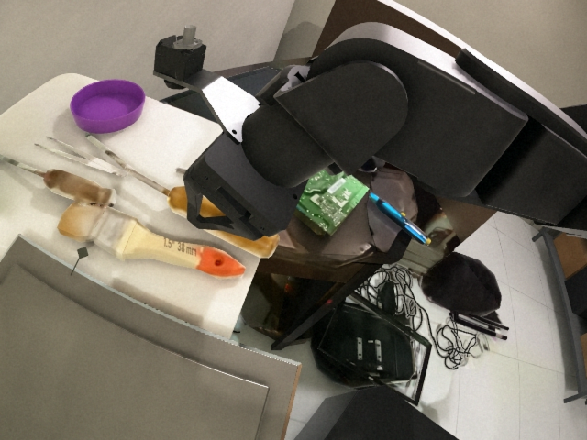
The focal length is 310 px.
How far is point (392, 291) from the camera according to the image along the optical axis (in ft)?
3.854

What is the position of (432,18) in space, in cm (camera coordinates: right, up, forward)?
(81.3, 117.8, 138.8)

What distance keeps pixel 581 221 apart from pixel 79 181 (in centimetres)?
41.4

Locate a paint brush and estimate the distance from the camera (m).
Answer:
(102, 219), 0.220 m

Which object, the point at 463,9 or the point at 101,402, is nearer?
the point at 101,402

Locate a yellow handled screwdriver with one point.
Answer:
[178, 205]

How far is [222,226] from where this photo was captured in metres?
0.224

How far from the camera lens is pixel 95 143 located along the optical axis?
0.886ft

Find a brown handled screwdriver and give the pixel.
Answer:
[99, 194]

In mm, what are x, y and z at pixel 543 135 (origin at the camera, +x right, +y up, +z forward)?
(130, 44, 117)

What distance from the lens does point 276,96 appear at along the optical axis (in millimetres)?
137

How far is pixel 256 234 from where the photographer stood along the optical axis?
0.666 ft

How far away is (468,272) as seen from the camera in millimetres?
1294

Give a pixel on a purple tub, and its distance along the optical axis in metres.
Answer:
(94, 113), 0.300 metres

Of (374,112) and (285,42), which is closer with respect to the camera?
(374,112)

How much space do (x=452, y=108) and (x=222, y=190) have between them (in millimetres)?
139

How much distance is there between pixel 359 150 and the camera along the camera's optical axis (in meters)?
0.141

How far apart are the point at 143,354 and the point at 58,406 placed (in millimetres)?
72

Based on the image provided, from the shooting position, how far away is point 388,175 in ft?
2.045

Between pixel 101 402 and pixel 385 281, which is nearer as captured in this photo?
pixel 101 402

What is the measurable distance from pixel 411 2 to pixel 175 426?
1984 millimetres
